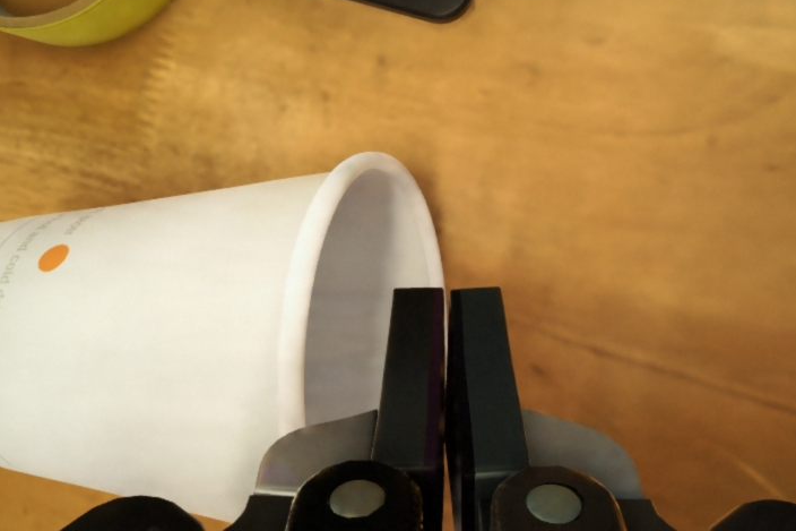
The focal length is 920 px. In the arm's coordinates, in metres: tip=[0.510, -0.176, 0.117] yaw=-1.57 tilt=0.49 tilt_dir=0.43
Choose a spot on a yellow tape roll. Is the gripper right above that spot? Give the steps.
Yellow tape roll: pixel (127, 10)
Spot straight below the gripper: (523, 287)
Error right in the picture ≈ -0.102 m
Error up in the picture ≈ 0.072 m
Picture right, in the arm's axes = (cos(yaw), sin(yaw)) = (cos(-1.57), sin(-1.57)) = (0.001, -1.000)
Picture up, in the arm's axes = (-sin(yaw), cos(yaw)) = (1.000, 0.001)
Move = error right · picture right + error up · picture up = -0.102 · (0.001, -1.000) + 0.072 · (1.000, 0.001) = (0.072, 0.102) m
Goal = tip + move = (0.510, -0.176) + (0.072, 0.102) = (0.582, -0.074) m
Distance to move = √(0.072² + 0.102²) = 0.125 m
Lined up (within 0.02 m)? 0.125 ≥ 0.02, so no
